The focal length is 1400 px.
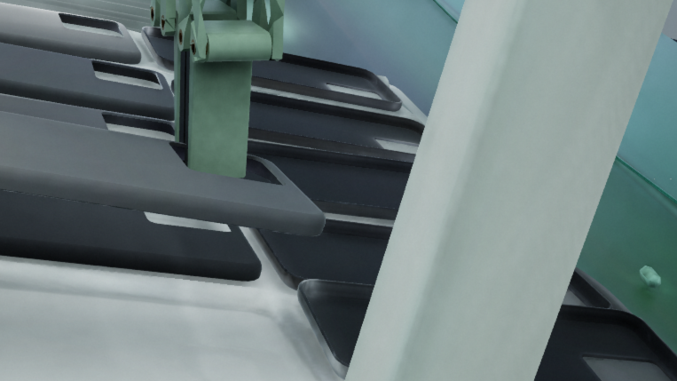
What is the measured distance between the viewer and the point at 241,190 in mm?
504

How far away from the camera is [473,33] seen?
1.291 ft

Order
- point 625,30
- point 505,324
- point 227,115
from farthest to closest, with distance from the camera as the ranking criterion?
point 227,115, point 505,324, point 625,30

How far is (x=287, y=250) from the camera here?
0.659 metres

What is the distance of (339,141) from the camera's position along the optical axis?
2.685ft

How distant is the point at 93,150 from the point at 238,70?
6.6cm

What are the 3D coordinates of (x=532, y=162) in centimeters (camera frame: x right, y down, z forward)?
(5.4, -0.8, 38.5)

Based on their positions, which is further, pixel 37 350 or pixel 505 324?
pixel 37 350

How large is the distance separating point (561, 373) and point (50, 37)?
0.417 m

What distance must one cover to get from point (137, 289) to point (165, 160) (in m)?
0.078

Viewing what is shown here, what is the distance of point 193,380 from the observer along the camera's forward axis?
0.510 meters

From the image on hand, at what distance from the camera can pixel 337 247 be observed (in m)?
0.680

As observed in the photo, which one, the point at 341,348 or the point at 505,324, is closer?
the point at 505,324

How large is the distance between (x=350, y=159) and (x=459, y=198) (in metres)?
0.417

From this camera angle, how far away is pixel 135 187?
471mm

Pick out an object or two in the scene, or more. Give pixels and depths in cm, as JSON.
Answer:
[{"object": "black phone case", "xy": [134, 184], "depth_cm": 47.4}]

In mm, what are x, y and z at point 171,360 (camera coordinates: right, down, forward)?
(-62, 63, 522)

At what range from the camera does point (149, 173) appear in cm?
49.3
